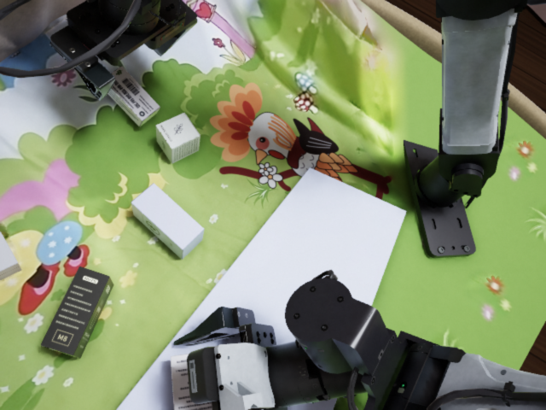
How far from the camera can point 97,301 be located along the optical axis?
46.3 centimetres

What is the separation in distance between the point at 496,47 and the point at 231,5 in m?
0.41

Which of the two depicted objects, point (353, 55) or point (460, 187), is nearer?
point (460, 187)

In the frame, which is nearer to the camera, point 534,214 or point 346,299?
point 346,299

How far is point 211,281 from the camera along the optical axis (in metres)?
0.53

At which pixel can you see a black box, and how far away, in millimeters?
[73, 312], 455 millimeters

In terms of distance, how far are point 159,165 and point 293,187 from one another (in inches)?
7.02

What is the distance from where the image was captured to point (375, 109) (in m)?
0.66

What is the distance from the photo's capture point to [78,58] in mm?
336

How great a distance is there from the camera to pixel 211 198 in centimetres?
57.6

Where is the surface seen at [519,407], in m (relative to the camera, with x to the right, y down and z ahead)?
(0.153, 0.125, 0.279)

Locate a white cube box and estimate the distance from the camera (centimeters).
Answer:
(175, 142), 55.1 centimeters

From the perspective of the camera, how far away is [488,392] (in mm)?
291

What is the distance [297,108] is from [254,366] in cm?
38.9

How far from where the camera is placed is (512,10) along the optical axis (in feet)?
1.09

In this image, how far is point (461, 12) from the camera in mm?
327

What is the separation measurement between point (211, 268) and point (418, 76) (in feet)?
1.35

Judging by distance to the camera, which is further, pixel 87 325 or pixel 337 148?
pixel 337 148

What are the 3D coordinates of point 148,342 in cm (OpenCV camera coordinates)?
(-13.7, 15.1, 49.5)
